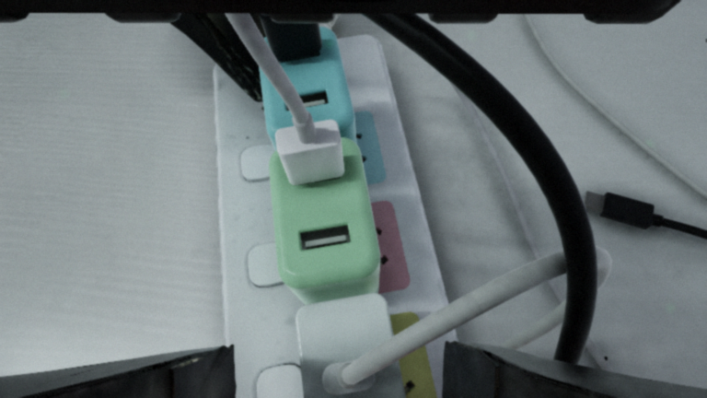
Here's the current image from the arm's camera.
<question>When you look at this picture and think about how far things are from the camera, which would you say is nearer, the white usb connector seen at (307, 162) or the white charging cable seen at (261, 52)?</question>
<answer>Between the white usb connector seen at (307, 162) and the white charging cable seen at (261, 52), the lens is nearest to the white charging cable.</answer>
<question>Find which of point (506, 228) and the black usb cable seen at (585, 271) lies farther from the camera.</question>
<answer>Of point (506, 228) and the black usb cable seen at (585, 271), the more distant from the viewpoint is point (506, 228).</answer>
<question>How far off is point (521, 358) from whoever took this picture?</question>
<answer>The photo places point (521, 358) at a depth of 6.2 cm.</answer>
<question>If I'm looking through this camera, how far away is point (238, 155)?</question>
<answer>Point (238, 155) sits 16.6 cm from the camera.</answer>
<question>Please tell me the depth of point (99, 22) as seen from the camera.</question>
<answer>Point (99, 22) has a depth from the camera of 23.6 cm.</answer>
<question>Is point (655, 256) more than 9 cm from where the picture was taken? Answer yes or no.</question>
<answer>Yes</answer>
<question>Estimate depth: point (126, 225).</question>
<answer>The camera sees point (126, 225) at a depth of 18.6 cm.</answer>
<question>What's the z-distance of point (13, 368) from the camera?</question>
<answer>Point (13, 368) appears at a camera distance of 16.3 cm.</answer>
